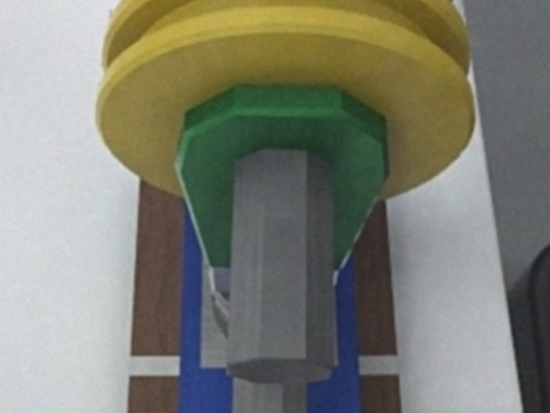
**Question:** Quick one: depth of the surface at <13, 178>, in mm?
**Answer:** Close to 311 mm.

**Question:** Quick one: depth of the thick pin at <269, 216>, in mm?
**Answer:** Close to 116 mm.

**Question:** Quick one: depth of the surface at <47, 404>, in mm?
**Answer:** Close to 279 mm.

